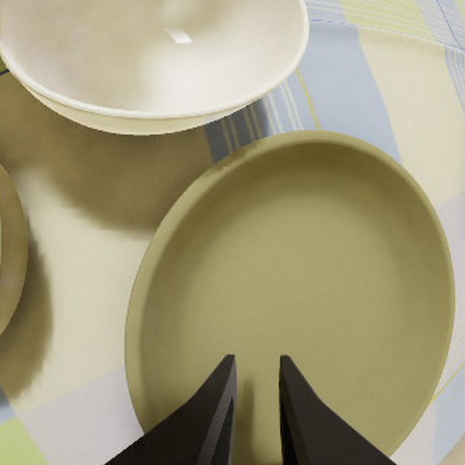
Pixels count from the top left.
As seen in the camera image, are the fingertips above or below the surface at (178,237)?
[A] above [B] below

B

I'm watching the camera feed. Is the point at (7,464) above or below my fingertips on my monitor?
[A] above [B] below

B

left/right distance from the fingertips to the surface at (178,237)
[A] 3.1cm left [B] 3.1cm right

A

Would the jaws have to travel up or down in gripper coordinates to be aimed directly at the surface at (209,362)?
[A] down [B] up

A

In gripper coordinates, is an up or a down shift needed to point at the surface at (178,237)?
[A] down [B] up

B

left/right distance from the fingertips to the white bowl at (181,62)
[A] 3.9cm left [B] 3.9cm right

A

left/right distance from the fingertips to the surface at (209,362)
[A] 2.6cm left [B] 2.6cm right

A

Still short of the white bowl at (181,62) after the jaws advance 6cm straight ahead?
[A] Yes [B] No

A

